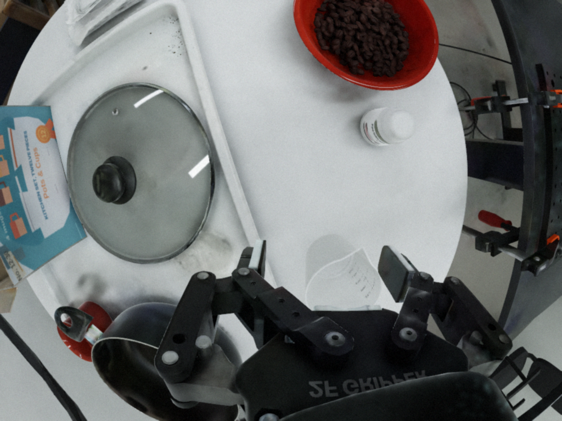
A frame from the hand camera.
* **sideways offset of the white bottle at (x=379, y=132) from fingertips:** Right: 6.9 centimetres.
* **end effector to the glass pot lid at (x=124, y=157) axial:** 10.1 centimetres.
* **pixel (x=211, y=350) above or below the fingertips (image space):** Below.
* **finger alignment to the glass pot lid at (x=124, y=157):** Left: 21.6 centimetres and up: 6.0 centimetres.
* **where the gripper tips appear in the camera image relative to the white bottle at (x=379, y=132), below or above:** Below.
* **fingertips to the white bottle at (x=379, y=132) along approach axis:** 9.0 centimetres.
